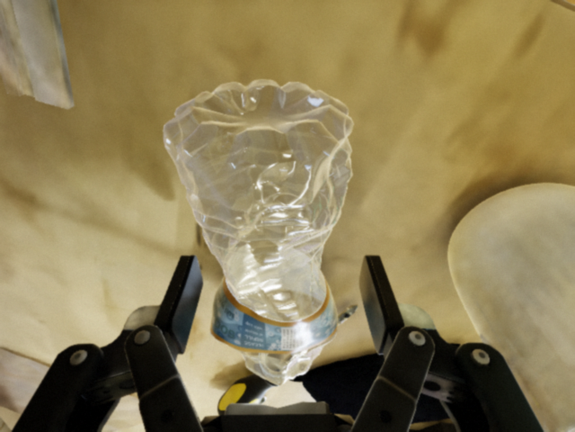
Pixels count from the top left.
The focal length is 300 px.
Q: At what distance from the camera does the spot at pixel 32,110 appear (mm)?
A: 130 mm
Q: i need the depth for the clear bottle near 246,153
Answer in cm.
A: 7.7 cm
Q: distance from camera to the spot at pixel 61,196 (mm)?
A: 159 mm
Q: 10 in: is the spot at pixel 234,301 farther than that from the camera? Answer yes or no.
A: No
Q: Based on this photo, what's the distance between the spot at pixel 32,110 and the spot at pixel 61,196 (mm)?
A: 47 mm
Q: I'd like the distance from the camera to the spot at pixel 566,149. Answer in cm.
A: 14.2 cm
